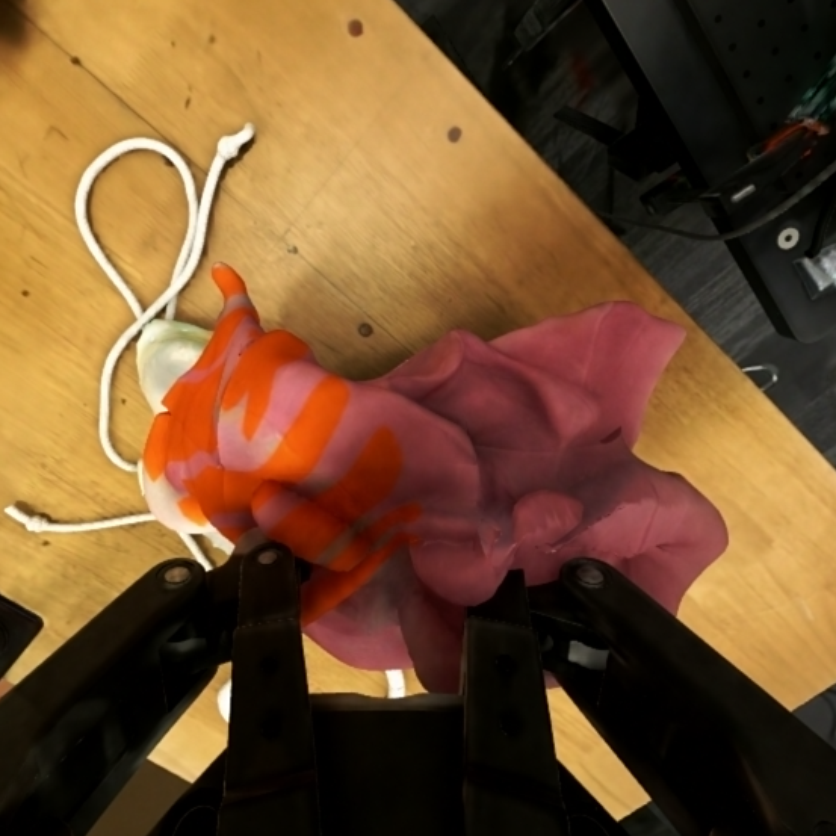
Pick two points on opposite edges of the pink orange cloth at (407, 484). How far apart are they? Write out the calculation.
True size ≈ 19.1 cm
Opposite edges: (142, 459), (722, 515)
Apparent size = √((722 − 142)² + (515 − 459)²) = 583 px
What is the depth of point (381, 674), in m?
0.382
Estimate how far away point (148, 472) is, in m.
0.181
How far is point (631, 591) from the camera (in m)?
0.089
